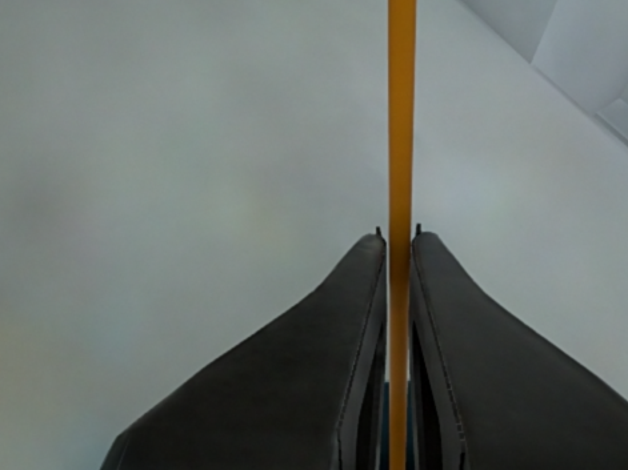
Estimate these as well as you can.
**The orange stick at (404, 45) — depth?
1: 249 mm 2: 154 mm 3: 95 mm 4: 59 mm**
3: 95 mm

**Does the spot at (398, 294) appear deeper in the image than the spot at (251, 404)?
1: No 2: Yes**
2: Yes

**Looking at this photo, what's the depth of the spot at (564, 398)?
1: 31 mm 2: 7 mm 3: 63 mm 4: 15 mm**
3: 63 mm

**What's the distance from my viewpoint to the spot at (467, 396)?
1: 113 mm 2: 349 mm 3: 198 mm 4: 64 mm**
4: 64 mm

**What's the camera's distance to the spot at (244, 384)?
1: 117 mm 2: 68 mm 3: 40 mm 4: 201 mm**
2: 68 mm

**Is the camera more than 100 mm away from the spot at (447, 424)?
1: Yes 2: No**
2: No

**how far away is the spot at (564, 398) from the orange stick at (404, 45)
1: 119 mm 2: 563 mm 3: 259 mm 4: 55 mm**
4: 55 mm

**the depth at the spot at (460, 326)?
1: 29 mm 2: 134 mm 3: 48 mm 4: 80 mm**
4: 80 mm

